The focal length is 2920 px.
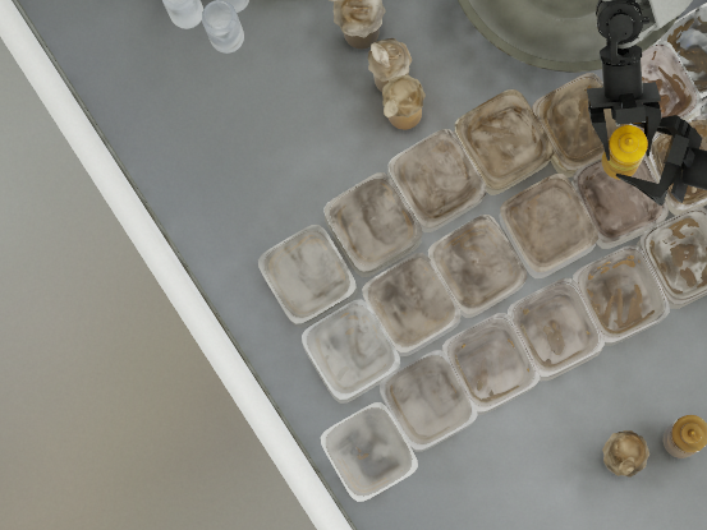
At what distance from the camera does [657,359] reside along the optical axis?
4.573 metres

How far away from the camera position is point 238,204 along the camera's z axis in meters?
4.623

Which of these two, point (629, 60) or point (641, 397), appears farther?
point (641, 397)

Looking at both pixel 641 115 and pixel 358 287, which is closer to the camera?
pixel 641 115

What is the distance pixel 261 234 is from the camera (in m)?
4.617

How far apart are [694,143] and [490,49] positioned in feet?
1.505

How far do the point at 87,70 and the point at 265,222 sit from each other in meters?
0.377

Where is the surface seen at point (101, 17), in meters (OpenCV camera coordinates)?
(-0.403, -0.397, 4.666)

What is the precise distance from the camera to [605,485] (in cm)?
455.3

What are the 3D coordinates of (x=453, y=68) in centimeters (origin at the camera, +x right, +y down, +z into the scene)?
(15.9, -31.3, 463.7)

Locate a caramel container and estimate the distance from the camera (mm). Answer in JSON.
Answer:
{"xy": [699, 250], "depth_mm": 4471}

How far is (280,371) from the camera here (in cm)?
459.0

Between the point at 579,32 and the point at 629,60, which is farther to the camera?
the point at 579,32

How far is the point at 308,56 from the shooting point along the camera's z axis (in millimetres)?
4647

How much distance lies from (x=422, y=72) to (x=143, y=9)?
18.03 inches

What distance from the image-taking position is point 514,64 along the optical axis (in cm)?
463.5

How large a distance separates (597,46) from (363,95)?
0.378m

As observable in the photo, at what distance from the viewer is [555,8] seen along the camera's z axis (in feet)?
15.228
